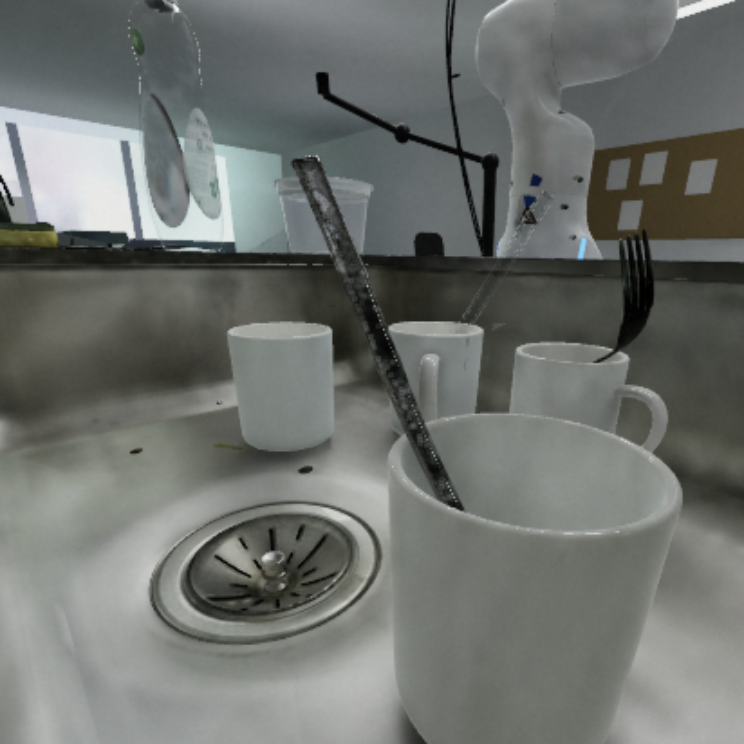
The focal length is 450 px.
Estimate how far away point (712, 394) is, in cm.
30.1
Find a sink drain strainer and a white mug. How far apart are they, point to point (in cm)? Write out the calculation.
Sink drain strainer: pixel (219, 573), depth: about 24.2 cm
White mug: pixel (551, 580), depth: about 9.5 cm
Gap across the image: about 14.1 cm
Depth gap = 24.2 - 9.5 = 14.7 cm
Total distance = sqrt(gap across the image^2 + depth gap^2) = sqrt(14.1^2 + 14.7^2) = 20.4 cm
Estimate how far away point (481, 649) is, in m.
0.107
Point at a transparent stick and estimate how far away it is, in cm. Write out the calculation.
Location: (504, 266)
Edge pixels: (457, 333), (548, 193)
Apparent span = sqrt((548 - 457)^2 + (333 - 193)^2) = 167 px
True span: about 11.0 cm
Depth = focal length * true span / apparent span = 450 * 11.0 / 167 = 29.6 cm
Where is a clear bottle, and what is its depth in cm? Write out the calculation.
Location: (174, 215)
Edge pixels: (139, 129), (207, 120)
Apparent span = sqrt((207 - 139)^2 + (129 - 120)^2) = 69 px
True span: about 7.7 cm
Depth = focal length * true span / apparent span = 450 * 7.7 / 69 = 50.2 cm
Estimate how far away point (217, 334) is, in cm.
44.2
